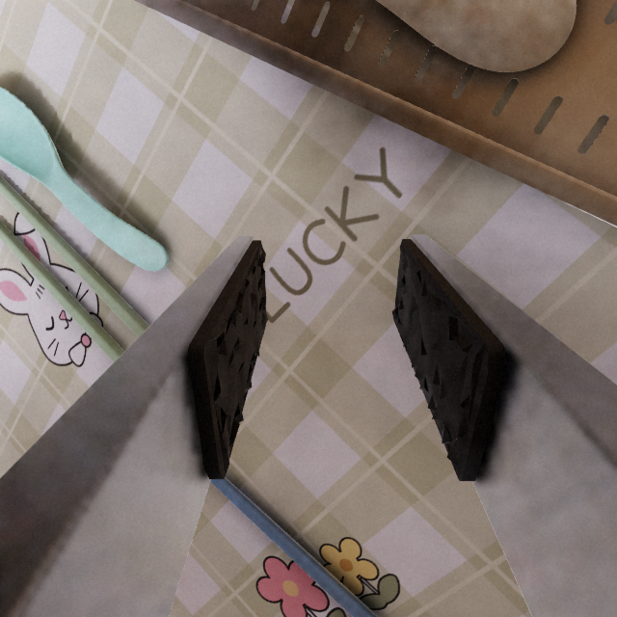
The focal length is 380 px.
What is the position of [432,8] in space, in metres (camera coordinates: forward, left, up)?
(0.125, -0.041, 0.099)

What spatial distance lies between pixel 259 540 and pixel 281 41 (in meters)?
0.245

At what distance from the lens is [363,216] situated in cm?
16.1

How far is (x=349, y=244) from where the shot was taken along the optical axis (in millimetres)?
165

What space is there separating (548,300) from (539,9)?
94 mm

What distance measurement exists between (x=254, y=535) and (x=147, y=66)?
25.0cm

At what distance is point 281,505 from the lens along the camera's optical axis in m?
0.200

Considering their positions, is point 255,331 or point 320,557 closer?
point 255,331

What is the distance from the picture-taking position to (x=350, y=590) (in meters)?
0.193

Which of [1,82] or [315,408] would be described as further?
[1,82]

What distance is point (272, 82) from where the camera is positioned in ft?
0.545

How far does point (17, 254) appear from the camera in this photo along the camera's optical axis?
0.231 meters

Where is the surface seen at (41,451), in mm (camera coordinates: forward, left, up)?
(30, 21, -11)

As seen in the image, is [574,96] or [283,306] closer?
[574,96]

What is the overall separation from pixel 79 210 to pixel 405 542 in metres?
0.227

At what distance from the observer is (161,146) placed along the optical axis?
0.191 meters

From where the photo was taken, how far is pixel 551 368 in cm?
3.9
